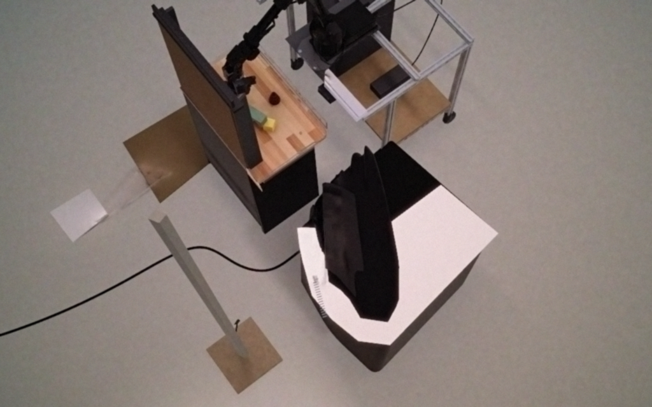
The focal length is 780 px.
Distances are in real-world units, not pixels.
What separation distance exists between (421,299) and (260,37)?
81.9 centimetres

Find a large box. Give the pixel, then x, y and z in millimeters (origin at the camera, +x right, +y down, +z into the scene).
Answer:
(427,206), at (288, 10, 2208)

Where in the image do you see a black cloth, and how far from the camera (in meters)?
(370, 290), 2.097 meters

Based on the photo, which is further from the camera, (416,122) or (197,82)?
(416,122)

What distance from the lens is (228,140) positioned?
2168 mm

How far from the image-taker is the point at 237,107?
6.120ft

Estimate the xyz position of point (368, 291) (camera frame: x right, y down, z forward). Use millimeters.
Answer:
(116, 237, 2096)

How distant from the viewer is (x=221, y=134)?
2.208 metres

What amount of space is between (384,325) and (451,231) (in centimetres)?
33.1

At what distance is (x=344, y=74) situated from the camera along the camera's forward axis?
8.980 feet

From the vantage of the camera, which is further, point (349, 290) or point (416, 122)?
point (416, 122)

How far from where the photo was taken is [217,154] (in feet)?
8.233

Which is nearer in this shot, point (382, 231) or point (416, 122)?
point (382, 231)

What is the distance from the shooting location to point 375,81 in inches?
105.64

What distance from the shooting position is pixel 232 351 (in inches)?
99.92

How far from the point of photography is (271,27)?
2071 mm

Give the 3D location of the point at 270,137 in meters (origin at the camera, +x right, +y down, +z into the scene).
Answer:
(-0.158, -0.191, 2.241)

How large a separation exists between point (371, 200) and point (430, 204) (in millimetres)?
171

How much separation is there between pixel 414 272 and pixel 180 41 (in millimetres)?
870
